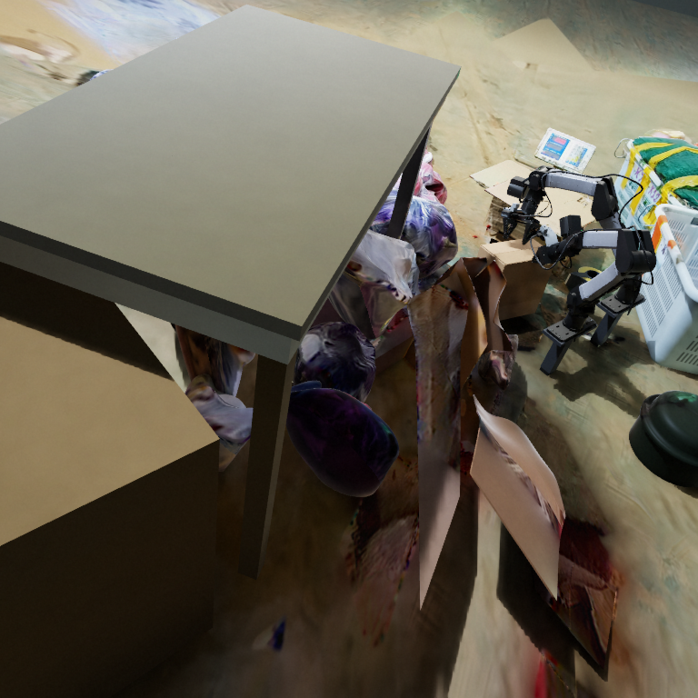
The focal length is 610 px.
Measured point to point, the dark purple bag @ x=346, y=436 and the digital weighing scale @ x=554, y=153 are 1.98 m apart.
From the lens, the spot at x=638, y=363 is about 2.34 m away.
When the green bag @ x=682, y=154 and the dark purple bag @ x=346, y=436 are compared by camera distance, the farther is the green bag.
